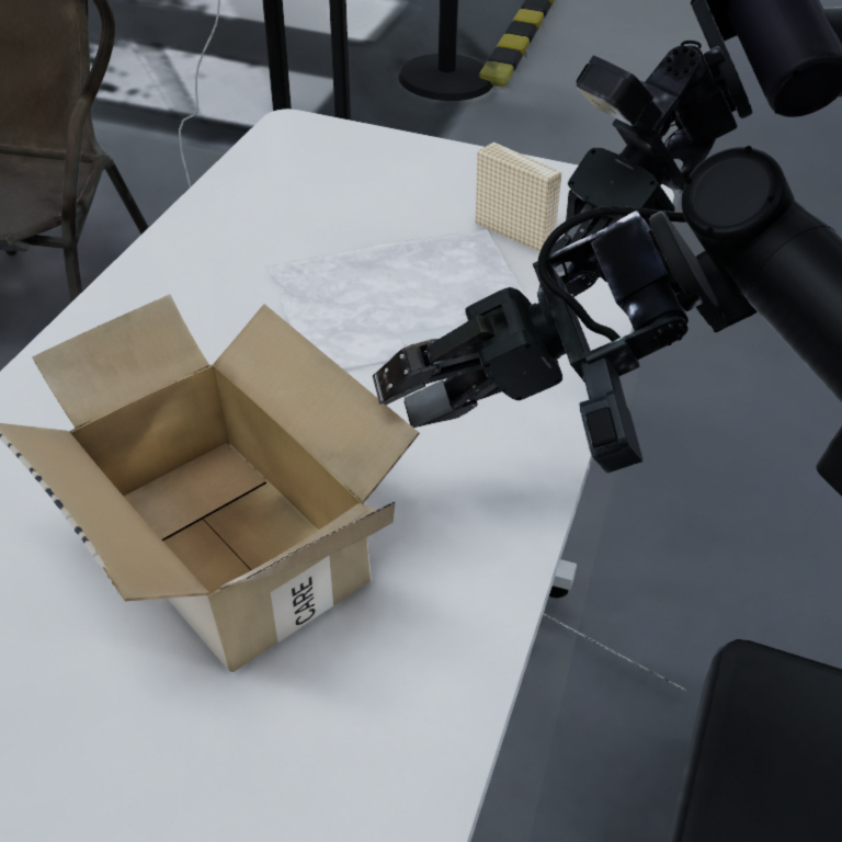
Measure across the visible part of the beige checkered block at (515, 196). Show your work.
True size ≈ 10.9 cm
Endpoints: (476, 179), (557, 215)
Size in the image = sqrt((557 - 476)^2 + (215 - 179)^2) = 89 px
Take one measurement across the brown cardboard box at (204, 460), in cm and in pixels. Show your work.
True size ≈ 32.1 cm
Endpoints: (62, 342), (358, 588)
Size in the image = sqrt((358 - 62)^2 + (588 - 342)^2) = 385 px
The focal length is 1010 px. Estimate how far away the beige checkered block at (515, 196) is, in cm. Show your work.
Distance = focal length * true size / size in the image = 1010 * 10.9 / 89 = 123.7 cm
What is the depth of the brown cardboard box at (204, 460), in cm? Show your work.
Distance = focal length * true size / size in the image = 1010 * 32.1 / 385 = 84.2 cm
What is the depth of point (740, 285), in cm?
72.2
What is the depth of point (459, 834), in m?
0.705
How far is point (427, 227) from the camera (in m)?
1.265
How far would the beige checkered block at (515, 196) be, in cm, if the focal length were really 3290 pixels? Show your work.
Distance = focal length * true size / size in the image = 3290 * 10.9 / 89 = 402.9 cm
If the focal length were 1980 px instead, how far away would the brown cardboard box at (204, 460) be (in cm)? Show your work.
Distance = focal length * true size / size in the image = 1980 * 32.1 / 385 = 165.1 cm
